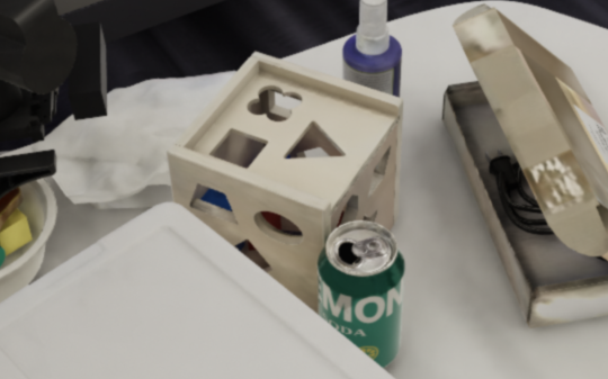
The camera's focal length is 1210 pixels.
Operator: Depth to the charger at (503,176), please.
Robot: 1.058 metres
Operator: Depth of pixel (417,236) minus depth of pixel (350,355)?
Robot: 0.239 metres
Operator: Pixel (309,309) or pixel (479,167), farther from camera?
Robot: Pixel (479,167)
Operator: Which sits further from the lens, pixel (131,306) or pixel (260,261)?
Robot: Pixel (260,261)
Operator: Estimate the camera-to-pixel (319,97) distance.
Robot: 0.998 metres
